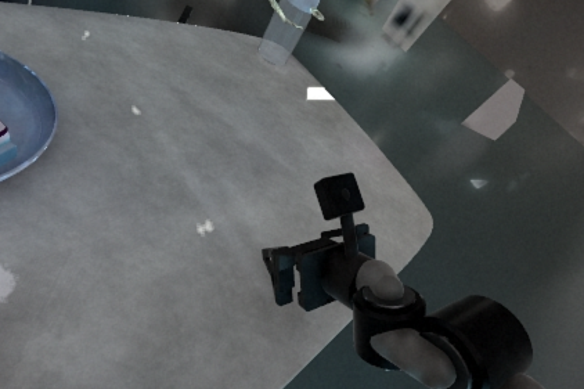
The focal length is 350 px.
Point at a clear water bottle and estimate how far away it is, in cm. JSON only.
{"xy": [291, 20], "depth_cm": 77.3}
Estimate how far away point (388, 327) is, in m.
0.268
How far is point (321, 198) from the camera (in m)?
0.362
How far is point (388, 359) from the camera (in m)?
0.268
